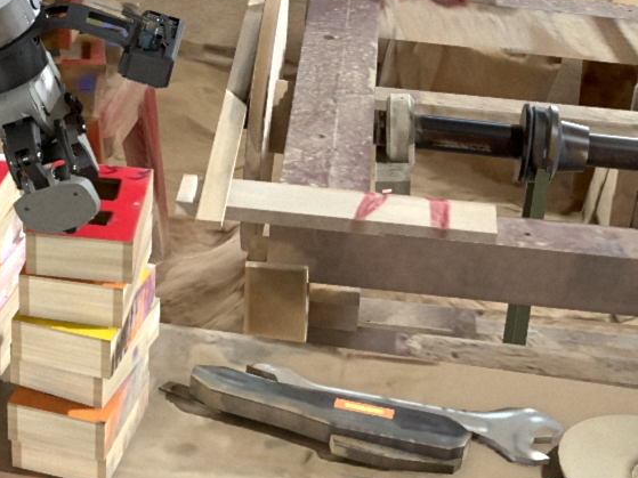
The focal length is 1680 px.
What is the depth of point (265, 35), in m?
1.744
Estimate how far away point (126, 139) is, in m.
2.767
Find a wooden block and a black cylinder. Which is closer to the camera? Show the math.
Wooden block: pixel (55, 293), depth ≈ 128.2 cm
Black cylinder: pixel (555, 137), depth ≈ 180.7 cm
Depths: 128.2 < 180.7
Closer: wooden block
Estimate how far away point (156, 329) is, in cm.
140.2
